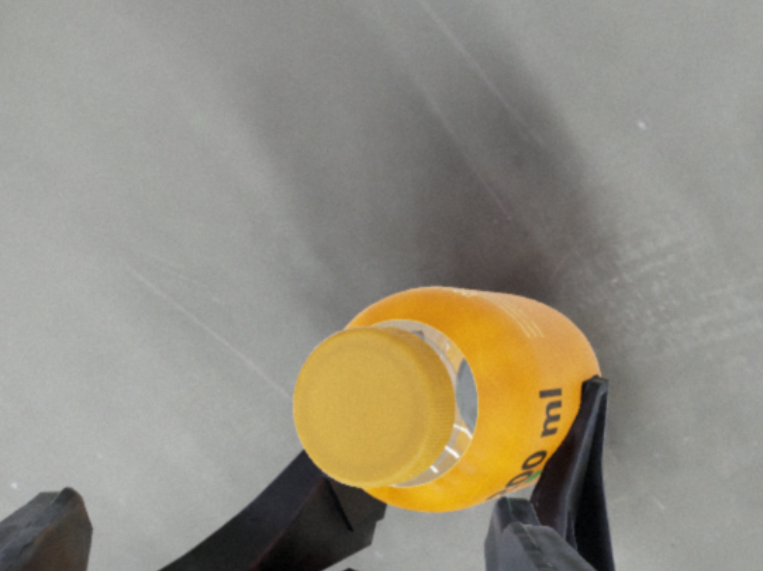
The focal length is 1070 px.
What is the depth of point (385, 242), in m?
0.36
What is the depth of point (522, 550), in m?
0.12
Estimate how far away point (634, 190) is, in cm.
31.7
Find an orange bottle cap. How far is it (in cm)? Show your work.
Position in the image: (390, 429)
Opposite edges: (373, 325), (373, 488)
Span in pixels = 488 - 325 = 163 px
Real span ≈ 3.9 cm
Distance from the camera = focal length · real span / span in pixels = 1070 · 3.9 / 163 = 25.6 cm
